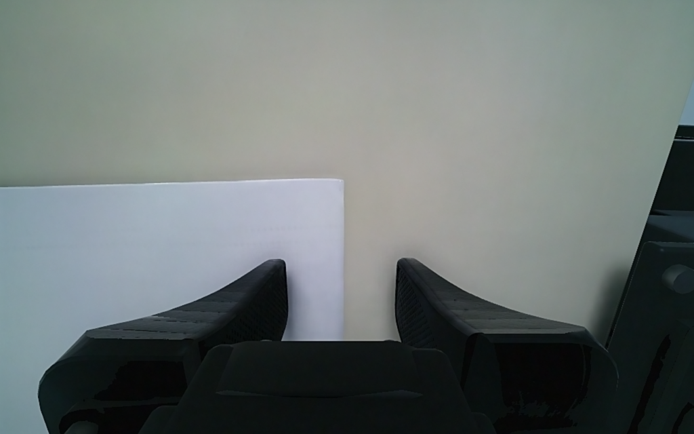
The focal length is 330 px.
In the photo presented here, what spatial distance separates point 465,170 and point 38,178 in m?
0.156

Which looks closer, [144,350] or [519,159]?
[144,350]

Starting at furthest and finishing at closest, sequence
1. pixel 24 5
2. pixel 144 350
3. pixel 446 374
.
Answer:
1. pixel 24 5
2. pixel 144 350
3. pixel 446 374

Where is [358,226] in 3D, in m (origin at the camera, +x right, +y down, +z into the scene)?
(0.004, 0.004, 0.128)

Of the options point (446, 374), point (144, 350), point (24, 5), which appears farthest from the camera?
point (24, 5)

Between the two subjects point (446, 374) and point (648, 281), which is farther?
point (648, 281)

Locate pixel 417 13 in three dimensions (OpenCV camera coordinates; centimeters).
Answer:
(2.3, -6.5, 10.6)

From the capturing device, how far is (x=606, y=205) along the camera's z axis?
0.415 ft

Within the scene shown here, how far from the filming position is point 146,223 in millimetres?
123

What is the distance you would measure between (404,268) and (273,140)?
6.3 centimetres

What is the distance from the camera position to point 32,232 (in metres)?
0.124

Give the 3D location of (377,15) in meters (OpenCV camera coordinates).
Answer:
(0.010, -0.064, 0.106)

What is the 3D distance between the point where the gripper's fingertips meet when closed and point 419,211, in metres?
0.040

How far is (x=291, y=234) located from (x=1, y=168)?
10.6cm

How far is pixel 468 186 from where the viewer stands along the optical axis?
12.3 centimetres

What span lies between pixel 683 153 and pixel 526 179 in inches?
7.99

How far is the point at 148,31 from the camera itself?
10.6 centimetres

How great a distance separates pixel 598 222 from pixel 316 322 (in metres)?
0.118

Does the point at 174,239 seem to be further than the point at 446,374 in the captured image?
Yes

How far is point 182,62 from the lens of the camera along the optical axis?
10.9 centimetres

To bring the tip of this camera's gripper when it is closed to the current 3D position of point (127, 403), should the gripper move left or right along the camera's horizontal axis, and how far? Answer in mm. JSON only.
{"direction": "left", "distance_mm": 29}

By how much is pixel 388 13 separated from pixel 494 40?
0.118 feet

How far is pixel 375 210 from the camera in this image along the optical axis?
12.6 centimetres

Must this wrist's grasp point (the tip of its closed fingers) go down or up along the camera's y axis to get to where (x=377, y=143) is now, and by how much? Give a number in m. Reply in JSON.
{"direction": "up", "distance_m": 0.051}

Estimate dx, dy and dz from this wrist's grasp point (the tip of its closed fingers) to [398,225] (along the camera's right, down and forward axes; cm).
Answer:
(2.2, -2.1, 0.4)

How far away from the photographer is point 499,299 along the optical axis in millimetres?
138

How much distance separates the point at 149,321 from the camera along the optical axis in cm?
6.4
